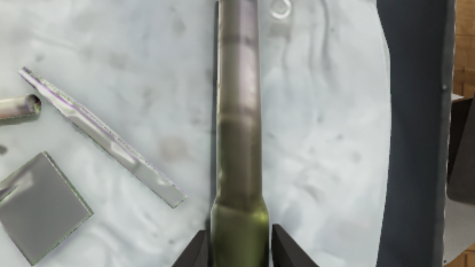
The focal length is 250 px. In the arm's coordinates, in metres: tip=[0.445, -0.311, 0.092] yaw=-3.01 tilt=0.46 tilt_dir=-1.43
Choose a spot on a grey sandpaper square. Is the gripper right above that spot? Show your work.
Grey sandpaper square: at (46, 219)
Going straight down, the gripper lands at: (238, 231)
Offset right in the image ≈ -0.094 m
Offset up in the image ≈ 0.007 m
Image right, in the arm's axes = (cos(yaw), sin(yaw)) = (cos(-3.01), sin(-3.01)) = (-0.991, -0.131)
Image up, in the arm's axes = (-sin(yaw), cos(yaw)) = (0.131, -0.991)
Move = offset right × image right + offset up × image up = -0.094 × (-0.991, -0.131) + 0.007 × (0.131, -0.991) = (0.094, 0.005) m
New position = tip + move = (0.445, -0.311) + (0.094, 0.005) = (0.539, -0.306) m
Distance to move = √(0.094² + 0.005²) = 0.094 m
Lined up (within 0.02 m)? 0.094 ≥ 0.02, so no
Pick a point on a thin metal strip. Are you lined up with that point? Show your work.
Thin metal strip: at (156, 179)
Going straight down, the gripper lands at: (238, 231)
Offset right in the image ≈ -0.039 m
Offset up in the image ≈ 0.025 m
Image right, in the arm's axes = (cos(yaw), sin(yaw)) = (cos(-3.01), sin(-3.01)) = (-0.991, -0.131)
Image up, in the arm's axes = (-sin(yaw), cos(yaw)) = (0.131, -0.991)
Move = offset right × image right + offset up × image up = -0.039 × (-0.991, -0.131) + 0.025 × (0.131, -0.991) = (0.042, -0.020) m
New position = tip + move = (0.445, -0.311) + (0.042, -0.020) = (0.487, -0.331) m
Distance to move = √(0.042² + (-0.020)²) = 0.047 m
Lined up (within 0.02 m)? 0.047 ≥ 0.02, so no
